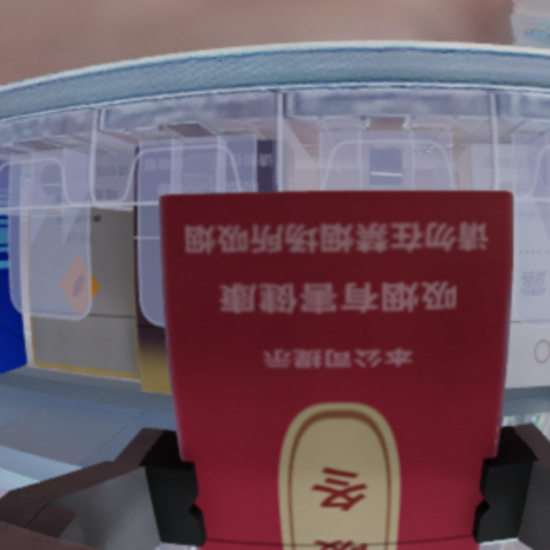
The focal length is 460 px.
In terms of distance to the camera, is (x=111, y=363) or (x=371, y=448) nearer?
(x=371, y=448)

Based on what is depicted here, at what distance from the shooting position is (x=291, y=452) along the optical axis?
0.072 metres

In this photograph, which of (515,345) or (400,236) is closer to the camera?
(400,236)

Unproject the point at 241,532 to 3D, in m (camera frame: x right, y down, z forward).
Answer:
(-0.007, 0.048, 0.076)

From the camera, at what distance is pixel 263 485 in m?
0.074

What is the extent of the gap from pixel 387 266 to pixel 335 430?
2.8cm

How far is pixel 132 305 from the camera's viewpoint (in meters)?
0.172

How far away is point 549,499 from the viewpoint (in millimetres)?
60

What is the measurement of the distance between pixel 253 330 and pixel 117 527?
42 millimetres

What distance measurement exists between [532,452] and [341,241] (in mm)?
50

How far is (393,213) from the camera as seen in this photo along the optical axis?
0.212 feet

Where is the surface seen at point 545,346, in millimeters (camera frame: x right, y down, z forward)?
(96, 28, 142)

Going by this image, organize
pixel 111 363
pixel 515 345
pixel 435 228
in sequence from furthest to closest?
pixel 111 363 > pixel 515 345 > pixel 435 228

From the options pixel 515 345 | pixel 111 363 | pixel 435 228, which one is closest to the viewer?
pixel 435 228

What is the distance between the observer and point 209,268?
69 mm

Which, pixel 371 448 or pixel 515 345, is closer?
pixel 371 448

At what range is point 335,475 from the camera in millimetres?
72

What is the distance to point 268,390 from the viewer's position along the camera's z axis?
2.79 inches

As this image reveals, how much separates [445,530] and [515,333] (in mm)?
94

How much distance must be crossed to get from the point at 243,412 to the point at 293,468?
1.3cm

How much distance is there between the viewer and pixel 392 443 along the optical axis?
0.070m

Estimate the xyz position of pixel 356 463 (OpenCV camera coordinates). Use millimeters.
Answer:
(13, 32, 71)
